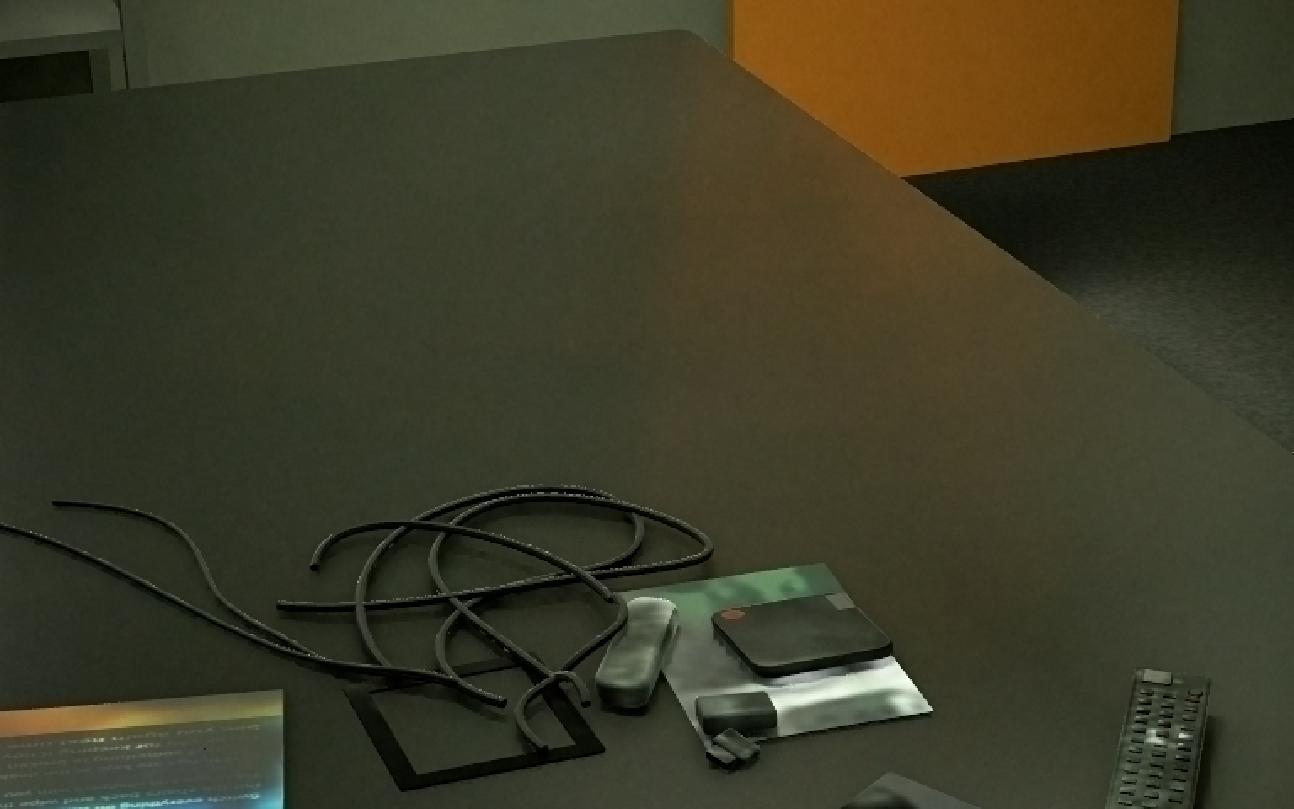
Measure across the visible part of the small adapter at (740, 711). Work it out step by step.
True span ≈ 4.4 cm
Endpoints: (696, 716), (774, 708)
Span in pixels = sqrt((774 - 696)^2 + (716 - 708)^2) = 78 px
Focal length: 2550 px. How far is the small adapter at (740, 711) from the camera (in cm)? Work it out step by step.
Distance from the camera = focal length * true span / span in pixels = 2550 * 4.4 / 78 = 143.8 cm
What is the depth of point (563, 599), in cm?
158.6
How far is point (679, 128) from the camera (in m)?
2.50
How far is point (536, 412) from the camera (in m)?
1.86
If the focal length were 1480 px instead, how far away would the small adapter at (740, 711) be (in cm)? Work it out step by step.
Distance from the camera = focal length * true span / span in pixels = 1480 * 4.4 / 78 = 83.5 cm
